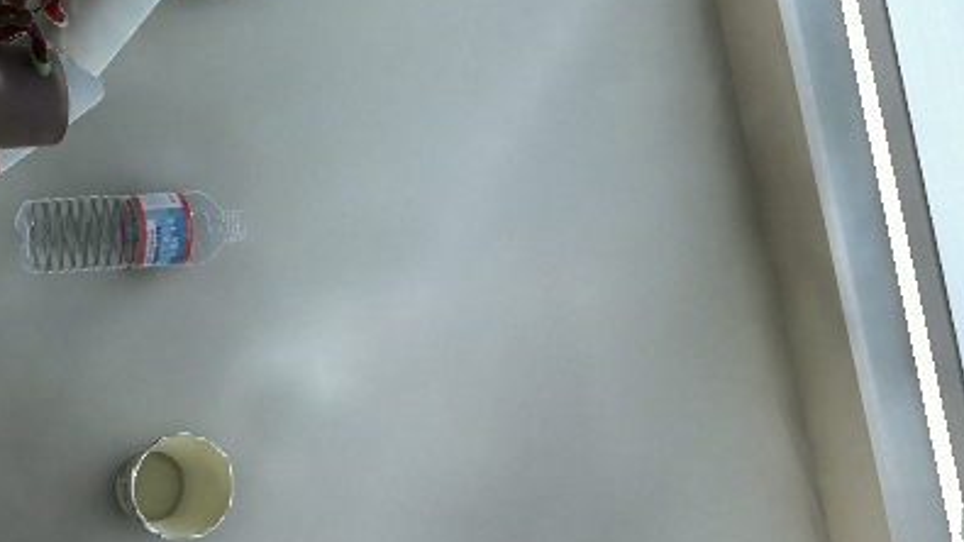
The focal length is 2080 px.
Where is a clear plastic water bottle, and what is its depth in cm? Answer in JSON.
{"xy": [176, 238], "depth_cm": 178.6}
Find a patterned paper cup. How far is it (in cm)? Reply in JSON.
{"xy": [154, 494], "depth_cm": 180.7}
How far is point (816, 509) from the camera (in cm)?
210.4
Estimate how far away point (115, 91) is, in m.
1.84
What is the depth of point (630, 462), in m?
2.02
